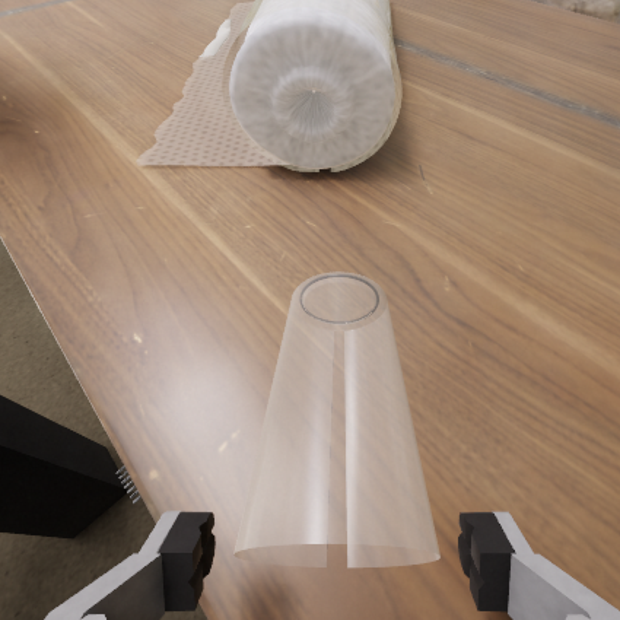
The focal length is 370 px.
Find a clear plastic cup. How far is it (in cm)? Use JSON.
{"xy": [308, 469], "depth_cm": 11.9}
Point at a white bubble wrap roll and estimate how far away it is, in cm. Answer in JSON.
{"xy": [323, 43], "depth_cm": 23.5}
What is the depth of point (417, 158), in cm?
32.8
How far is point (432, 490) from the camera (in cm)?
17.1
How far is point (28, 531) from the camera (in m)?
0.74
